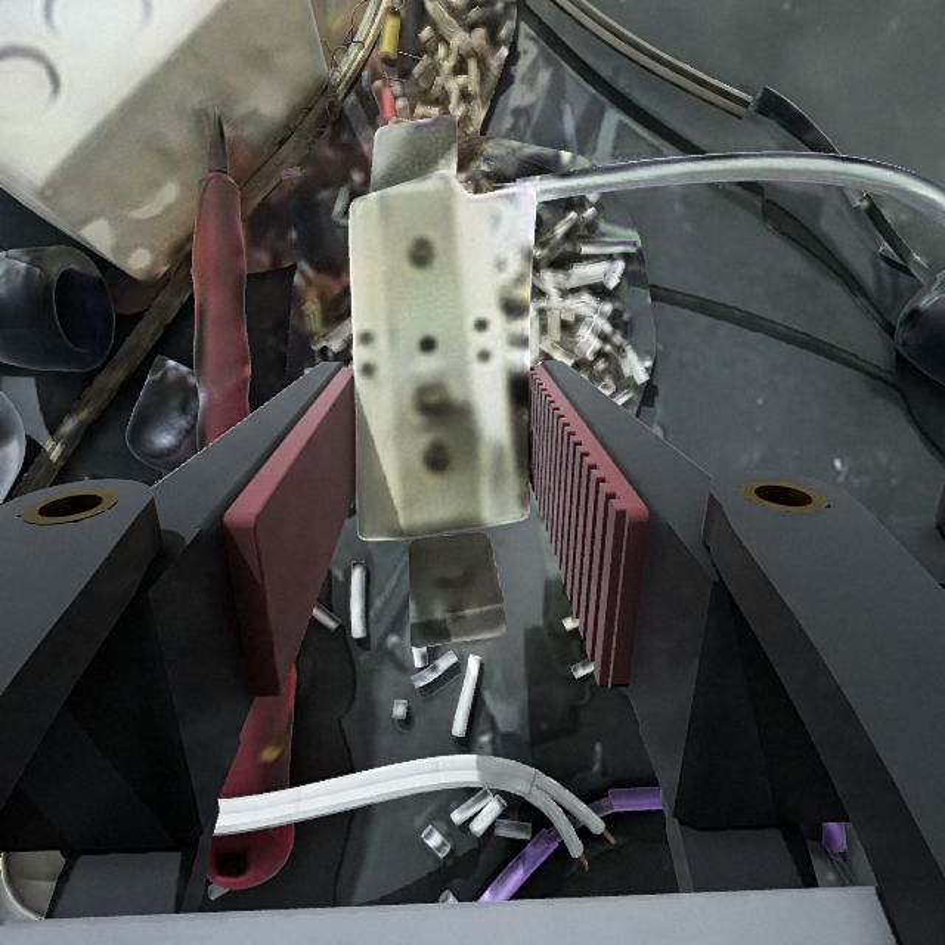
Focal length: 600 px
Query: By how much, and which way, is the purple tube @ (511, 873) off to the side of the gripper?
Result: 0.7in to the right
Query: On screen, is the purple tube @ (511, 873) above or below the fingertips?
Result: below
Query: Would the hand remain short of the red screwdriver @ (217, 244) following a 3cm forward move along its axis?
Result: yes
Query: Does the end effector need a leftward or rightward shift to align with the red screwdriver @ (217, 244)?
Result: left
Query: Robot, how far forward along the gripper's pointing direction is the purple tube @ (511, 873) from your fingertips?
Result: 0.3in
